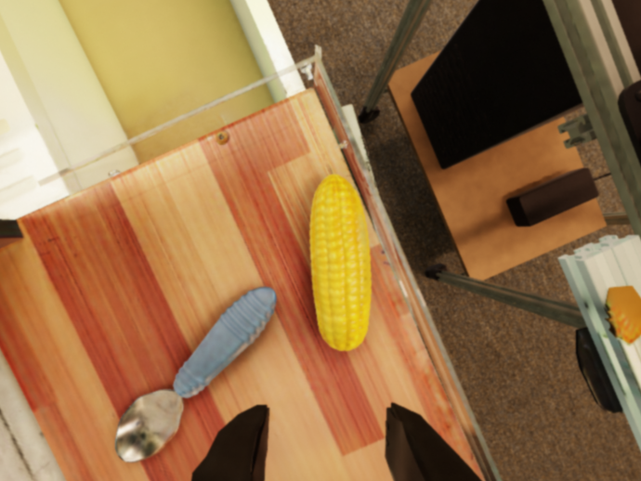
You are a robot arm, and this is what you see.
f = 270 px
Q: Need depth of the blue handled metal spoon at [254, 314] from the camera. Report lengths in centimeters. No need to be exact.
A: 15 centimeters.
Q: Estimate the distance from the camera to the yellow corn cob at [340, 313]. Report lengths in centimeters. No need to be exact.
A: 14 centimeters.
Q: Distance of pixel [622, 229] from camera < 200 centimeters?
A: Yes.
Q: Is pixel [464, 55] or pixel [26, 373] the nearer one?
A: Pixel [26, 373].
